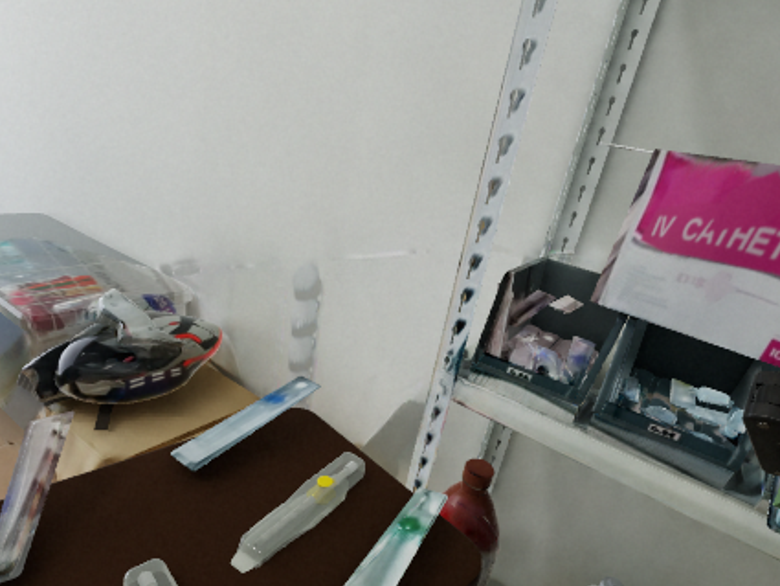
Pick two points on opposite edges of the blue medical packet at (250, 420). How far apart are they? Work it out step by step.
Actual span ≈ 13.2 cm
Edges: (180, 462), (314, 382)
Span in pixels = √((314 − 180)² + (462 − 382)²) = 156 px
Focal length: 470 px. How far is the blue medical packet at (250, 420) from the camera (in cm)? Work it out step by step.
Distance = focal length × actual span / span in pixels = 470 × 13.2 / 156 = 39.8 cm
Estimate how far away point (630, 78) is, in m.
0.62
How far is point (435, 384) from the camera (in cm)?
55.7
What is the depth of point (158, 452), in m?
0.37
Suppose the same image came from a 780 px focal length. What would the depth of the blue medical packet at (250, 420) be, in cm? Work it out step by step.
Distance = focal length × actual span / span in pixels = 780 × 13.2 / 156 = 66.0 cm
